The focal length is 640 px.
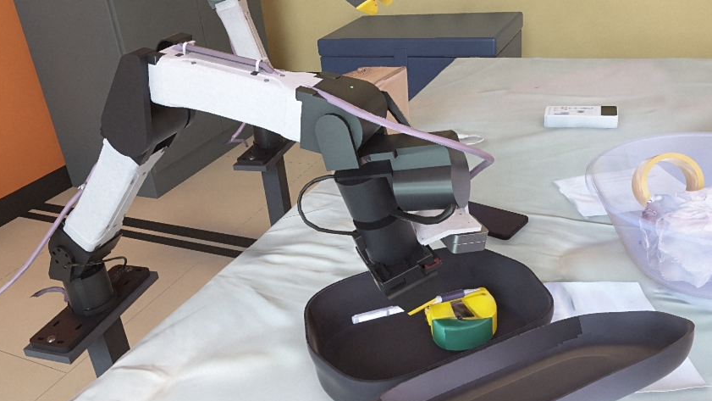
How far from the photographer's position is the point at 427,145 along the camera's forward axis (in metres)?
0.586

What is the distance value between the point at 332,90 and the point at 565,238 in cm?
56.7

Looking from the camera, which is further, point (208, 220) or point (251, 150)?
point (208, 220)

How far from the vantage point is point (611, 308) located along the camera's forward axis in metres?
0.853

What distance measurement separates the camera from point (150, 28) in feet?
7.651

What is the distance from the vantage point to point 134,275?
0.997 meters

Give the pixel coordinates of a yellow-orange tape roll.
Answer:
(690, 169)

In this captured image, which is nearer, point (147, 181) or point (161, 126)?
point (161, 126)

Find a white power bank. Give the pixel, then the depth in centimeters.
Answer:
[565,117], 141.0 centimeters

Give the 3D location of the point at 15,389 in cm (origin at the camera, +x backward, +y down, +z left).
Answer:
(-156.5, 46.9, 84.5)

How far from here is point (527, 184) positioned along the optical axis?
1.196 meters

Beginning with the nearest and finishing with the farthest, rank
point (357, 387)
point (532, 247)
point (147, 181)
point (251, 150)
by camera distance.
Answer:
point (357, 387) < point (532, 247) < point (251, 150) < point (147, 181)

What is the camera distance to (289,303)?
937 millimetres

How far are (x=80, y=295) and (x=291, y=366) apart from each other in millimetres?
330

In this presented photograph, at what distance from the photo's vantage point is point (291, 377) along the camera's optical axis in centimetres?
79.3

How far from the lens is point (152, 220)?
2.330m

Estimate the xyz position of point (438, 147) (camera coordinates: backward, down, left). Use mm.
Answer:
(-583, -48, -75)

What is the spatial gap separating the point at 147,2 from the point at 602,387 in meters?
2.211

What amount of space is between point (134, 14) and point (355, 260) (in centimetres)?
164.9
